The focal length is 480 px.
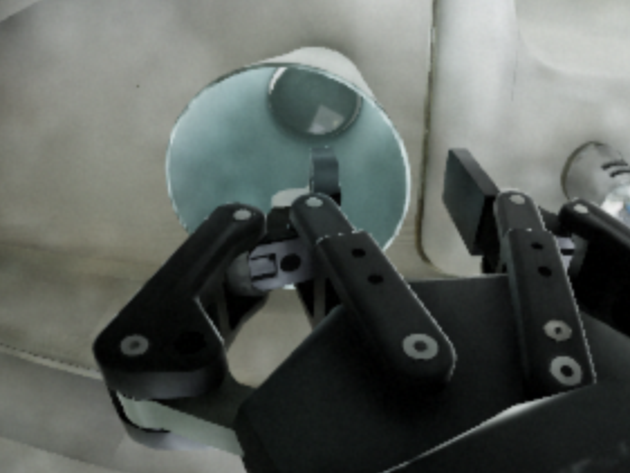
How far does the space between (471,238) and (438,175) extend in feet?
0.485

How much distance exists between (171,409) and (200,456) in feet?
0.697

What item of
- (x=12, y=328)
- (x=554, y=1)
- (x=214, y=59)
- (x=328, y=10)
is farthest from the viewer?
(x=554, y=1)

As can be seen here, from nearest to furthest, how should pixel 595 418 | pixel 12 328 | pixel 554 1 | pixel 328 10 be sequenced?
pixel 595 418 < pixel 328 10 < pixel 12 328 < pixel 554 1

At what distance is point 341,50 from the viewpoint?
261 millimetres

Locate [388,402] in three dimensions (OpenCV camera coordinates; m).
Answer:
(0.012, 0.027, 0.073)

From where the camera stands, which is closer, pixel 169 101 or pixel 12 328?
pixel 169 101

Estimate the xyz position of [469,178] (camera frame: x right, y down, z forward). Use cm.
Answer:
(4.8, -1.7, 14.3)

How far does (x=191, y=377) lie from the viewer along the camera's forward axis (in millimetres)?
77

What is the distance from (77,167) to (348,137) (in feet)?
0.654

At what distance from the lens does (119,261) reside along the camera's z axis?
0.359m

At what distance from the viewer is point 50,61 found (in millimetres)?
278

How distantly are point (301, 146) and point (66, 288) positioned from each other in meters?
0.232

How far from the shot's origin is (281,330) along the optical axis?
32.9 centimetres

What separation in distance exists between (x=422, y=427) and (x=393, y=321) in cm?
1.9

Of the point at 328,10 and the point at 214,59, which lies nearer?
the point at 328,10

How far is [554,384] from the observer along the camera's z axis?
6.6cm

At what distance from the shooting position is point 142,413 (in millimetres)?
81

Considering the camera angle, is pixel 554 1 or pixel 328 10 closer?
pixel 328 10

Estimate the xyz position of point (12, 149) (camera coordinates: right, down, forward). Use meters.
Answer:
(-0.235, -0.060, 0.317)

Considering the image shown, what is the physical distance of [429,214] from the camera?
0.300 m

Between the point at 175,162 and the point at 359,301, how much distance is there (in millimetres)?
114

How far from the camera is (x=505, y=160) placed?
27.6 centimetres
